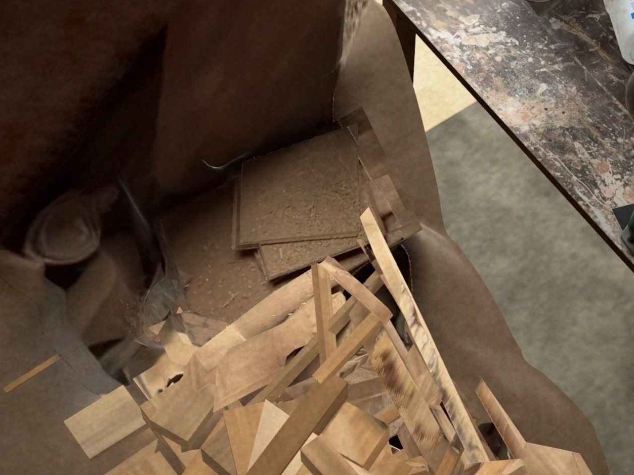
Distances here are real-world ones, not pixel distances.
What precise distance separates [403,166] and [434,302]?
284 millimetres

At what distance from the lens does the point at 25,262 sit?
8.591 feet

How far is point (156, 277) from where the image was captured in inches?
108.60

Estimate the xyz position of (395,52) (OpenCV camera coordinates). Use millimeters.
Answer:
(152, -359, 2821)

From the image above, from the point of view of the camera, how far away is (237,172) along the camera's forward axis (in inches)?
113.41

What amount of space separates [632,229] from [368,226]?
441 millimetres

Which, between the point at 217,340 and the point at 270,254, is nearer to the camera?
the point at 217,340

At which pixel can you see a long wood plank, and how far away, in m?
(369, 224), 2.372 m

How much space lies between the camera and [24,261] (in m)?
2.619

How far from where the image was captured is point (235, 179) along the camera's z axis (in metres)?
2.847

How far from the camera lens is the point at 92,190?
2.675 meters

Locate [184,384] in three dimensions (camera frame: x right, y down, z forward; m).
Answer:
(-0.223, 0.247, 2.448)

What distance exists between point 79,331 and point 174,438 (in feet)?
1.023

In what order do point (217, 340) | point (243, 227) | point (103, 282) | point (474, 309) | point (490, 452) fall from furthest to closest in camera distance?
point (474, 309), point (243, 227), point (103, 282), point (217, 340), point (490, 452)

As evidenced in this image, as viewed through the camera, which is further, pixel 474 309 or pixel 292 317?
pixel 474 309

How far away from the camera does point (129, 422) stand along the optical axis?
2503 mm

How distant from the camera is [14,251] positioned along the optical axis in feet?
8.602

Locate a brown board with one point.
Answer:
[311,179]

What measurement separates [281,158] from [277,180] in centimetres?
4.8
